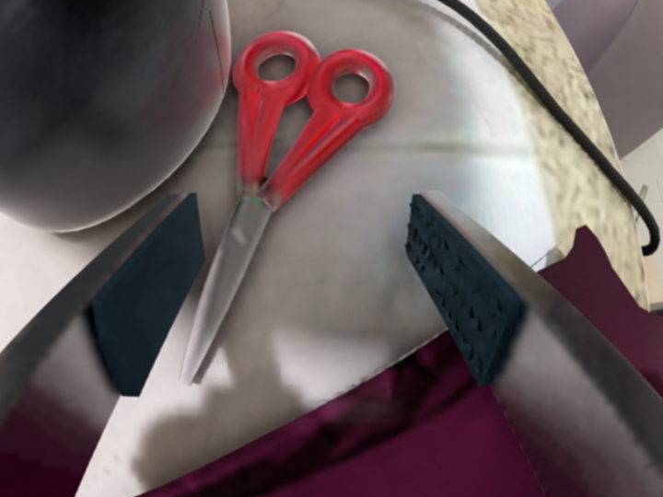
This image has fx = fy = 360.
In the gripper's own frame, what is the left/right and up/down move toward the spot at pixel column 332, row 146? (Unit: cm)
The sideways and vertical offset from the gripper's axis to the spot at pixel column 332, row 146 is 1.0 cm right and 1.7 cm up.
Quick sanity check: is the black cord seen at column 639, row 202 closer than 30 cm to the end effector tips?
yes
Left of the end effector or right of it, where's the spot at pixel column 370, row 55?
Hmm, right.
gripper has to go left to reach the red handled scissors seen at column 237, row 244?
yes
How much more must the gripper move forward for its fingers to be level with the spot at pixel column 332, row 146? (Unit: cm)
Around 2.9 cm forward.
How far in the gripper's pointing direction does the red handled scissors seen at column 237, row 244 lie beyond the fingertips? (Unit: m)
Approx. 0.010 m.
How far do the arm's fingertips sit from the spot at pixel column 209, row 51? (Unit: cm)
It's 5.7 cm.
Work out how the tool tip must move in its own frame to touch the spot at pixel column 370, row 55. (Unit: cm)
You'd move 2.7 cm right, 5.0 cm up and 5.3 cm forward.
